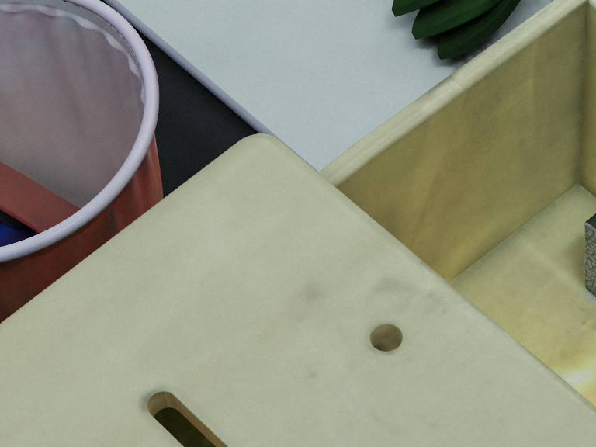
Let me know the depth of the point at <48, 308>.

545 millimeters.

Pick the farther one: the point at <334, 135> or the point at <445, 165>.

The point at <334, 135>.

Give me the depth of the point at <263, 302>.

538 millimeters.

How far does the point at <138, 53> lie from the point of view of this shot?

589 millimeters.

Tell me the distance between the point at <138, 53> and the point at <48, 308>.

86 millimeters.

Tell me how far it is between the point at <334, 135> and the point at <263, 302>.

172 millimeters.

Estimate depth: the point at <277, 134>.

704 millimeters.

